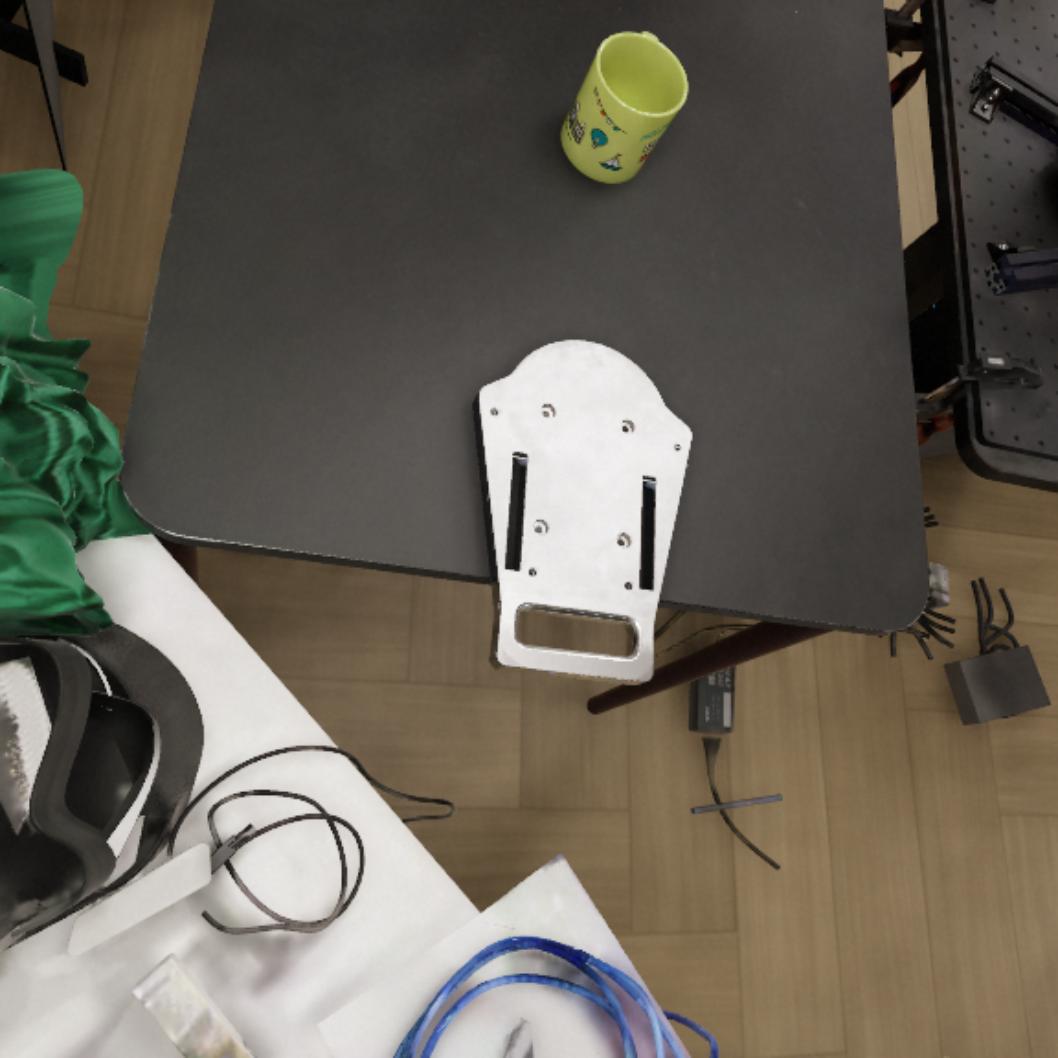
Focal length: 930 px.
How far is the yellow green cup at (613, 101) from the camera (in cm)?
81.4
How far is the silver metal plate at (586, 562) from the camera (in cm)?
77.7
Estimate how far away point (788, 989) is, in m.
1.50
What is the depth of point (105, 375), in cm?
143.3
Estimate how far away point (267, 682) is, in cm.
67.7
